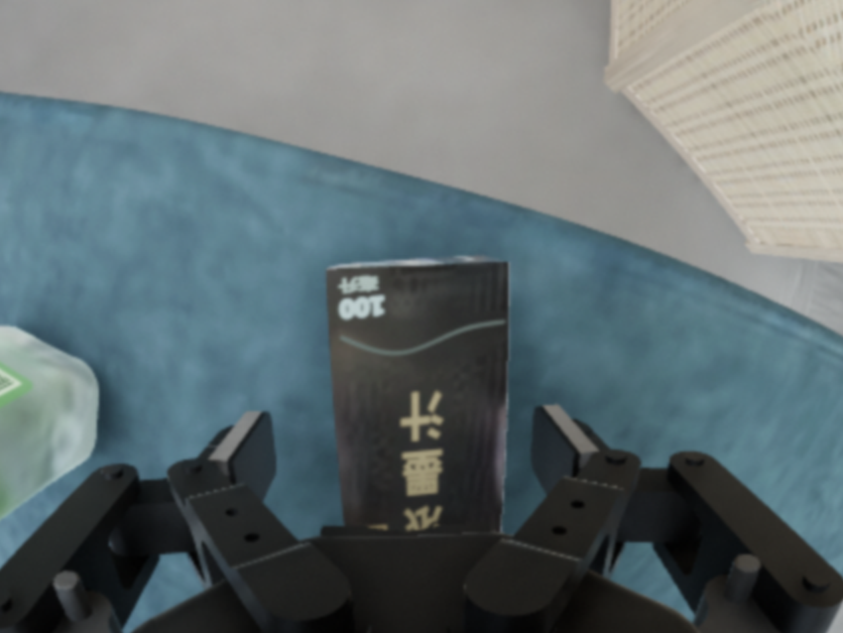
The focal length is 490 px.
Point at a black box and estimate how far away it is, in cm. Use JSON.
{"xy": [432, 468], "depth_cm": 13.4}
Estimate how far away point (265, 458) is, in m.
0.13
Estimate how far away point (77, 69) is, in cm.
82.2
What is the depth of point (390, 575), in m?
0.07
